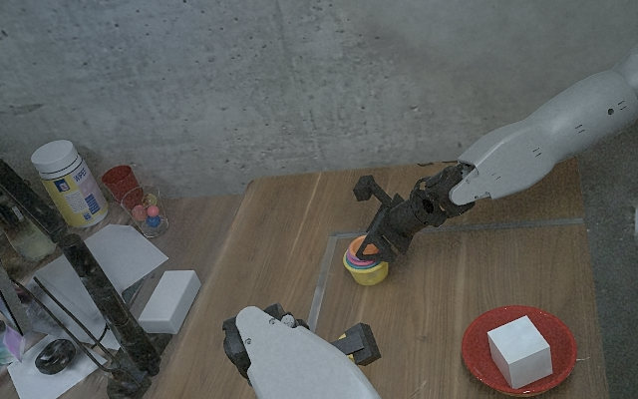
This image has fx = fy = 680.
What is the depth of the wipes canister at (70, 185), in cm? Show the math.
True span ≈ 23.2 cm
Edges: (47, 143), (92, 225)
Span in the image = √((92 - 47)² + (225 - 143)²) = 94 px
Depth = focal length × true span / span in the image = 680 × 23.2 / 94 = 167.8 cm
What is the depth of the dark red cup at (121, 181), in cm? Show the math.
True span ≈ 7.1 cm
Edges: (110, 191), (133, 173)
Span in the image = √((133 - 110)² + (191 - 173)²) = 29 px
Depth = focal length × true span / span in the image = 680 × 7.1 / 29 = 166.5 cm
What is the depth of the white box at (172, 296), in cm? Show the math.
True span ≈ 14.6 cm
Edges: (154, 332), (186, 270)
Span in the image = √((186 - 154)² + (332 - 270)²) = 70 px
Depth = focal length × true span / span in the image = 680 × 14.6 / 70 = 141.8 cm
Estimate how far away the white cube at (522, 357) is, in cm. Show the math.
True span ≈ 9.2 cm
Edges: (508, 323), (533, 381)
Span in the image = √((533 - 508)² + (381 - 323)²) = 63 px
Depth = focal length × true span / span in the image = 680 × 9.2 / 63 = 99.3 cm
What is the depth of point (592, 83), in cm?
107.2
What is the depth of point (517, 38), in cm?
129.7
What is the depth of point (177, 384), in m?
1.184
